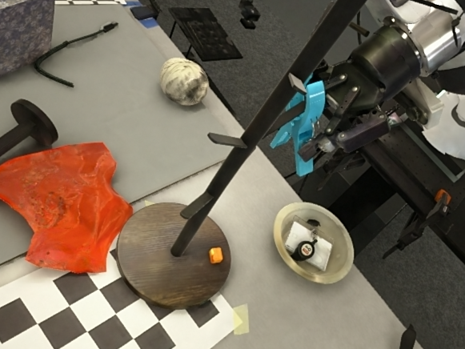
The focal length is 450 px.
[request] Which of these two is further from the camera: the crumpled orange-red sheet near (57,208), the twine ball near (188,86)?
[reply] twine ball
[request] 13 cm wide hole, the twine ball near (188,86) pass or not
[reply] Yes
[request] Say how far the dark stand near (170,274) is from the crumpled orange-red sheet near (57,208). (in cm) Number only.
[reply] 17.4
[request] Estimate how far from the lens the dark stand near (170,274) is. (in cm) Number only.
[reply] 64.1
